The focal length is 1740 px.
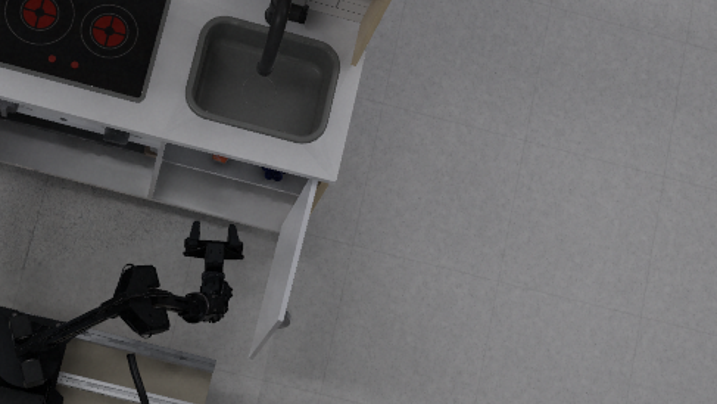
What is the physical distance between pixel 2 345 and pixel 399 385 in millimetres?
879

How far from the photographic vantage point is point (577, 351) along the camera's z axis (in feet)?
11.283

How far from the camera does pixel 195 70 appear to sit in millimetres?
2827

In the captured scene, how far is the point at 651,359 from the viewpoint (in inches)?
136.30

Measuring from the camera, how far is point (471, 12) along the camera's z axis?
3.577 m

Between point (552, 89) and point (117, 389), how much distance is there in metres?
1.174

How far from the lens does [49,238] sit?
3.313 metres

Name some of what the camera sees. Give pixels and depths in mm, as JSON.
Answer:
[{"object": "white cabinet door", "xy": [281, 261], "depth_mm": 3006}]

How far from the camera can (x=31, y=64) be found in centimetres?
278.4

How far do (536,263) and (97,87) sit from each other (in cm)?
107.1

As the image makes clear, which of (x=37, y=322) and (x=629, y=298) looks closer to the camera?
(x=37, y=322)

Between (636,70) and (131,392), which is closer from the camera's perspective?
(131,392)

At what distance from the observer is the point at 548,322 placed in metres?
3.444

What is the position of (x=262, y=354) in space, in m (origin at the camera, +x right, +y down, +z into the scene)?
(-0.183, 0.291, 3.329)

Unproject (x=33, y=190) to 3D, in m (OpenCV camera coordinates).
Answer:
(-0.620, -0.021, 3.329)

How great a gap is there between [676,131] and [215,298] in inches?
48.35

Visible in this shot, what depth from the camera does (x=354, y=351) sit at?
11.028 feet
